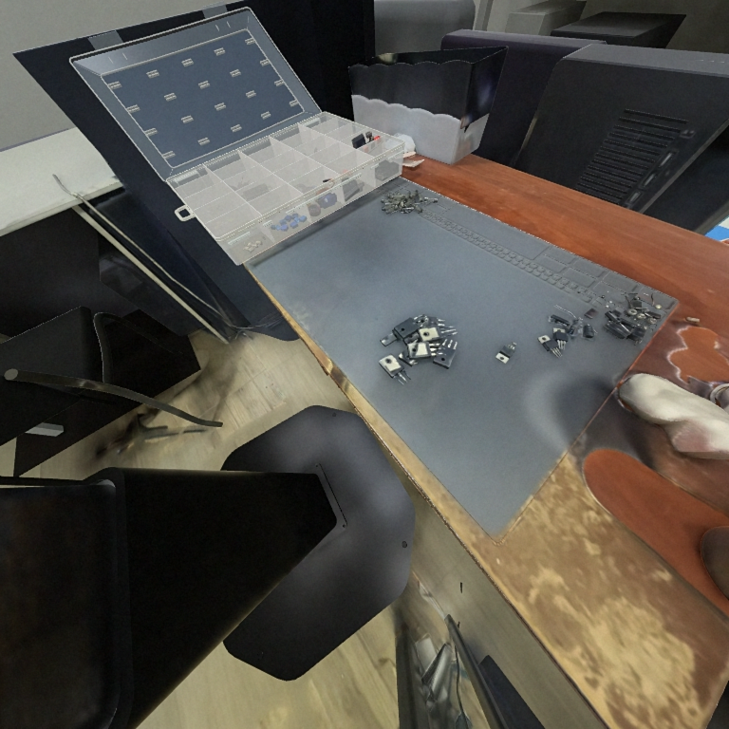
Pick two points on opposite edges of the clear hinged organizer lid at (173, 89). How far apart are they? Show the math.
Real size ≈ 33.1 cm
Opposite edges: (113, 117), (274, 43)
Size in the image = √((274 - 113)² + (117 - 43)²) = 177 px
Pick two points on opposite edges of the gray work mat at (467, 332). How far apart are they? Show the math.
Real size ≈ 39.6 cm
Opposite edges: (318, 221), (588, 422)
Size in the image = √((588 - 318)² + (422 - 221)²) = 337 px
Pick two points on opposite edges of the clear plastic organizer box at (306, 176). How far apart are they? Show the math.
Real size ≈ 34.2 cm
Opposite edges: (200, 222), (398, 138)
Size in the image = √((398 - 200)² + (222 - 138)²) = 215 px
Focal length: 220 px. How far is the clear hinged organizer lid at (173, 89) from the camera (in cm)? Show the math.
Distance from the camera = focal length × real size / size in the image = 220 × 33.1 / 177 = 41.1 cm
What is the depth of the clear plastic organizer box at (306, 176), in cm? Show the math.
Distance from the camera = focal length × real size / size in the image = 220 × 34.2 / 215 = 35.0 cm
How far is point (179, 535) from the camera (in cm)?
17.2
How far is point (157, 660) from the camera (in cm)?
12.3
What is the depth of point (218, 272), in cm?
94.5
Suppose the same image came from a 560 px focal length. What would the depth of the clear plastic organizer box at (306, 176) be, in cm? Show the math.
Distance from the camera = focal length × real size / size in the image = 560 × 34.2 / 215 = 89.1 cm
